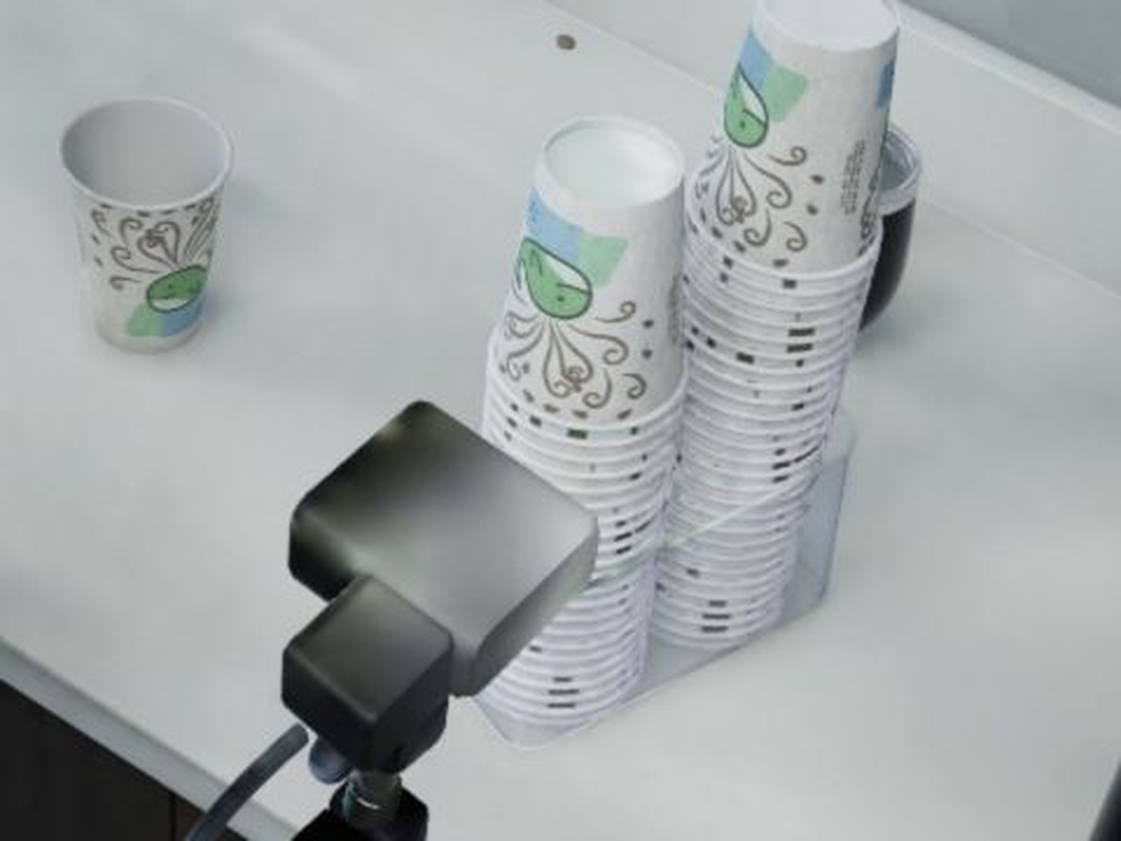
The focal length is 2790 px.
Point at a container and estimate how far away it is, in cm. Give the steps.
Location: (552, 704)
Edges: (501, 738), (843, 496)
Size in pixels = √((843 − 501)² + (738 − 496)²) = 419 px
Real size ≈ 20.2 cm
Distance from the camera = focal length × real size / size in pixels = 2790 × 20.2 / 419 = 134.5 cm
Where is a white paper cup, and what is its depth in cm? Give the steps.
Location: (124, 155)
Edges: (144, 96), (144, 354)
Size in pixels = 354 − 96 = 258 px
Real size ≈ 13.5 cm
Distance from the camera = focal length × real size / size in pixels = 2790 × 13.5 / 258 = 146.0 cm
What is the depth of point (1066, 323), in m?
1.593
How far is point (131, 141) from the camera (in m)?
1.456
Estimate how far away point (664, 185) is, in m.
1.151
